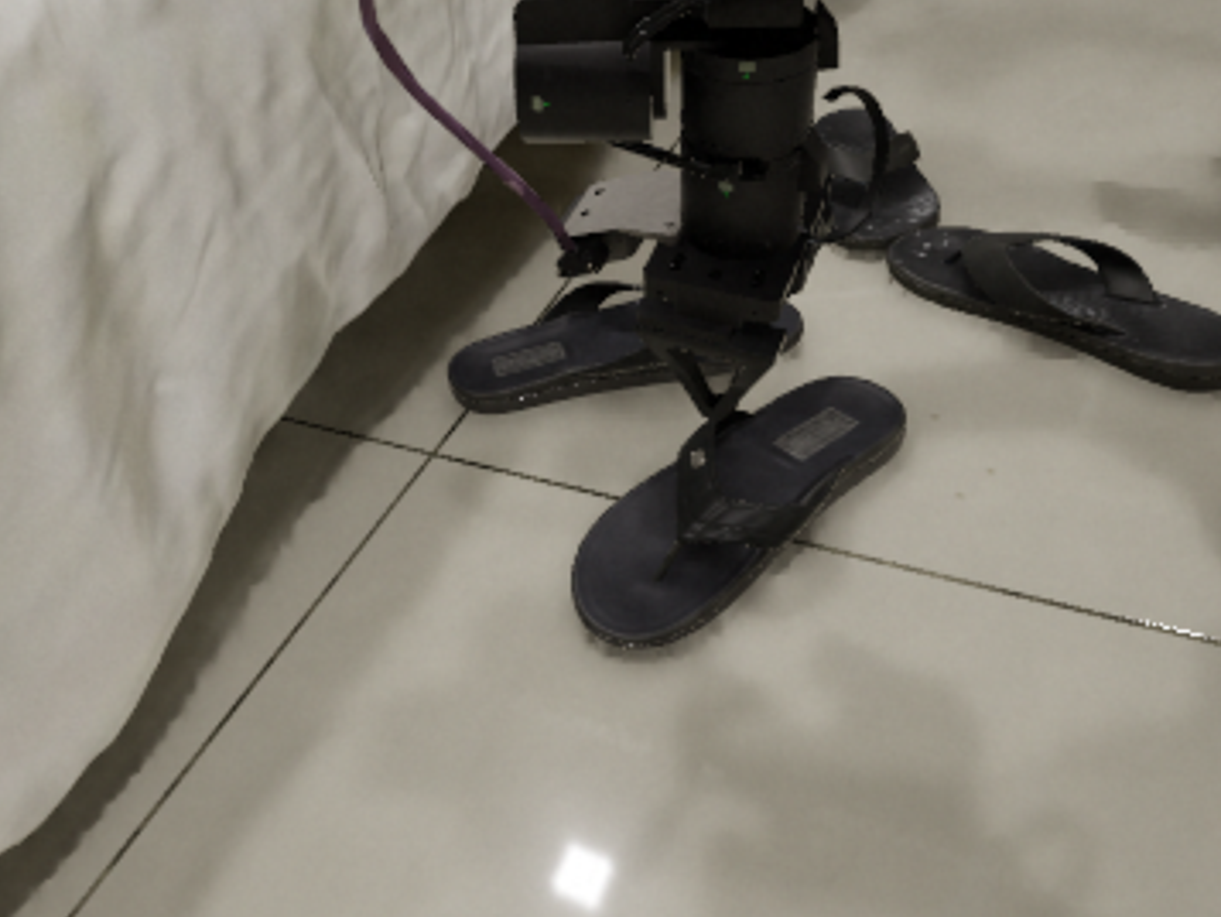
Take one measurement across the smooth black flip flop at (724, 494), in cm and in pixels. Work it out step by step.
Actual span ≈ 9.2 cm
Opposite edges: (680, 446), (779, 554)
Apparent span = √((779 - 680)² + (554 - 446)²) = 147 px
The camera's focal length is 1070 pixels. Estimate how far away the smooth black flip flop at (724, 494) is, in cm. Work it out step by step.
Depth = focal length × actual span / apparent span = 1070 × 9.2 / 147 = 67.0 cm
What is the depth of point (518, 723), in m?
0.61
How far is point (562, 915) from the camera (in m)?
0.51
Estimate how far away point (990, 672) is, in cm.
58.2
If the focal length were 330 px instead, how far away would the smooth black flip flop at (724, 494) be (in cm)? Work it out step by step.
Depth = focal length × actual span / apparent span = 330 × 9.2 / 147 = 20.7 cm
